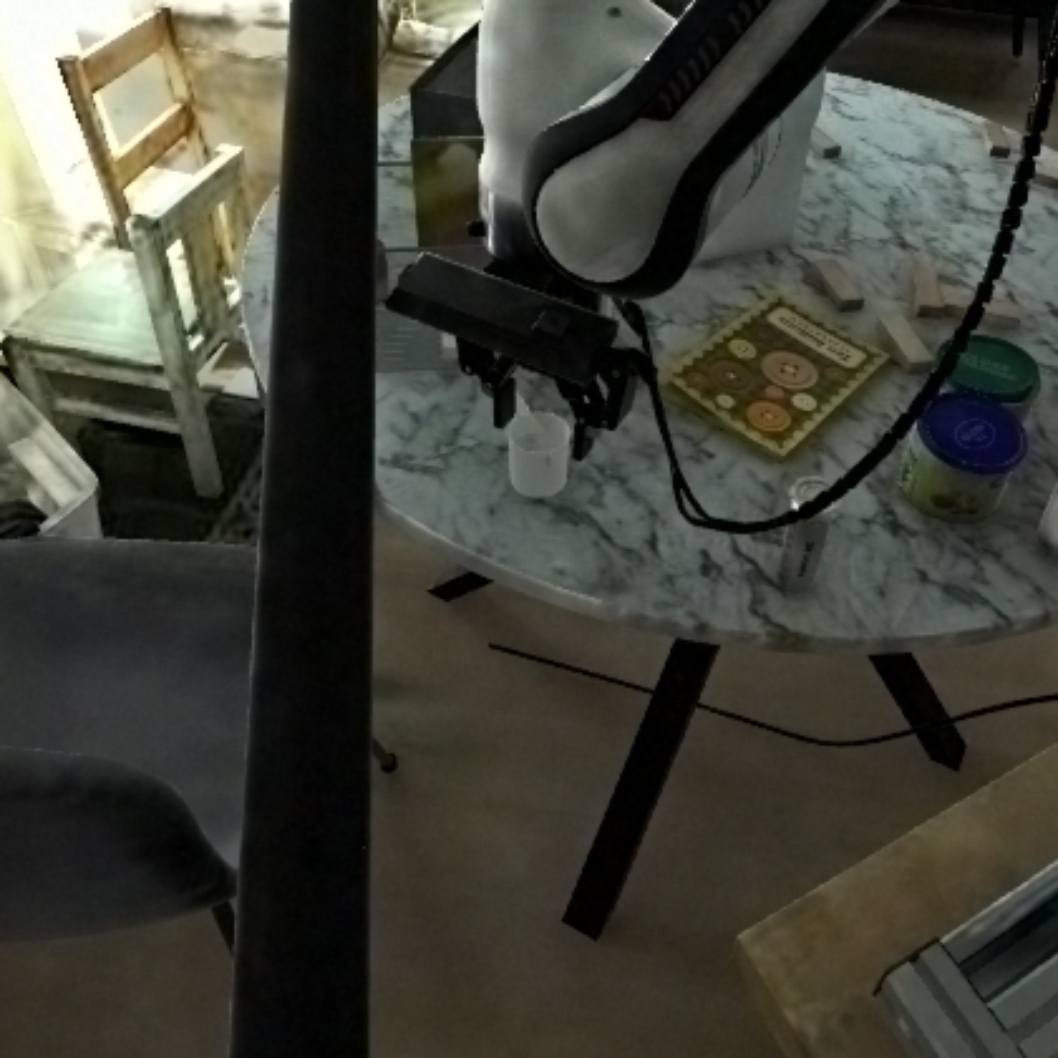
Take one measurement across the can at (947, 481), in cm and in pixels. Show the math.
Physical span ≈ 8.4 cm
Opposite edges: (902, 458), (997, 508)
Apparent span = √((997 - 902)² + (508 - 458)²) = 107 px
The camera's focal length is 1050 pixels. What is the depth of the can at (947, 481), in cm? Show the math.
Depth = focal length · physical span / apparent span = 1050 · 8.4 / 107 = 82.4 cm
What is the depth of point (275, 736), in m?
0.18
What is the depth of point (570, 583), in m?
0.75
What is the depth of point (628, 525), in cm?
80.1
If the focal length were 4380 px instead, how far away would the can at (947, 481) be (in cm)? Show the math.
Depth = focal length · physical span / apparent span = 4380 · 8.4 / 107 = 343.9 cm
